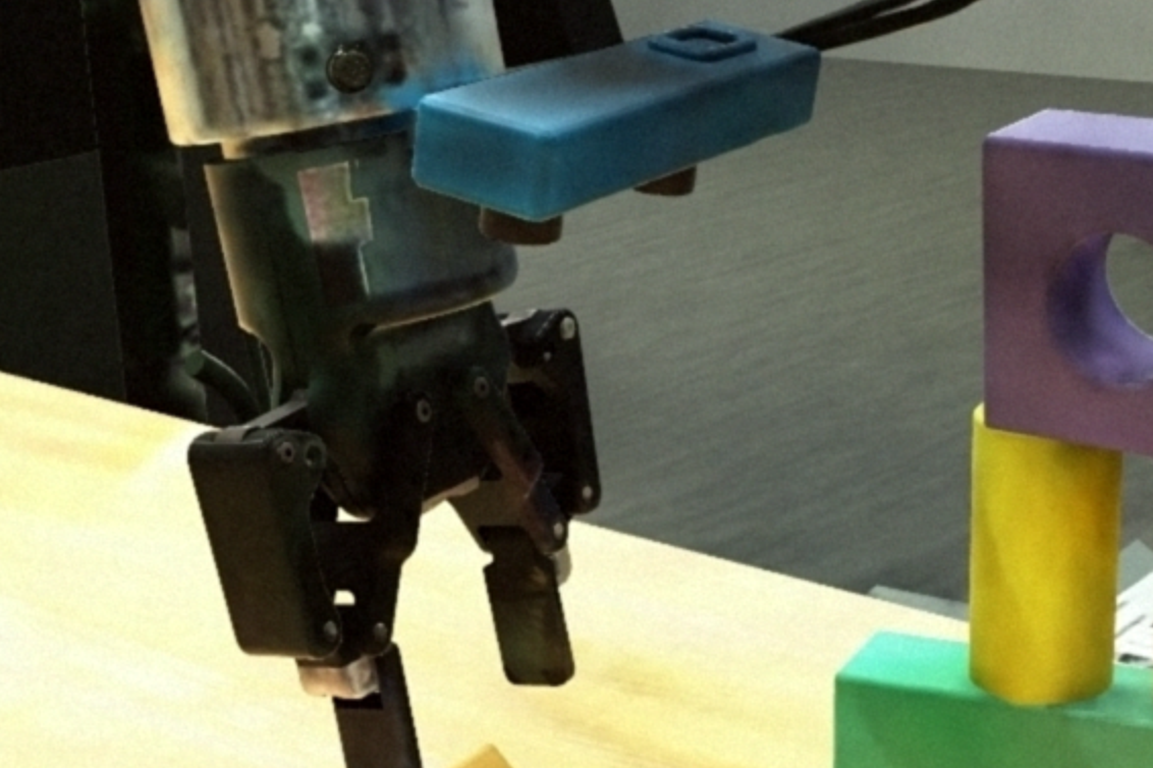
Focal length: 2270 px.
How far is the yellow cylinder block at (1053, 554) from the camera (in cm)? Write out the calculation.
True size ≈ 3.7 cm
Edges: (971, 553), (1117, 556)
Apparent size = √((1117 - 971)² + (556 - 553)²) = 146 px
Depth = focal length × true size / apparent size = 2270 × 3.7 / 146 = 57.5 cm
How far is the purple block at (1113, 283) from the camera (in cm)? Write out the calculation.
True size ≈ 8.2 cm
Edges: (1113, 114), (1113, 449)
Apparent size = 449 - 114 = 335 px
Depth = focal length × true size / apparent size = 2270 × 8.2 / 335 = 55.6 cm
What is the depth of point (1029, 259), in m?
0.555
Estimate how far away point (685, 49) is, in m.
0.560
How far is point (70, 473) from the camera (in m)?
1.060
